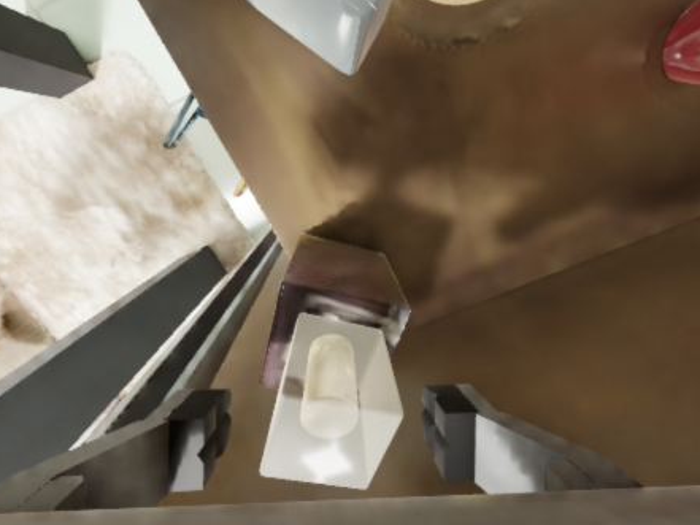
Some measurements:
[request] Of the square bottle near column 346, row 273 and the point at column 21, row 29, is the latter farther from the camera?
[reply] yes
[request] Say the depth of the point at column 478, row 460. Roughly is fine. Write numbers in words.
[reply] seven centimetres
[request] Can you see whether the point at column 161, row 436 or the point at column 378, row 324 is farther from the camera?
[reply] the point at column 378, row 324
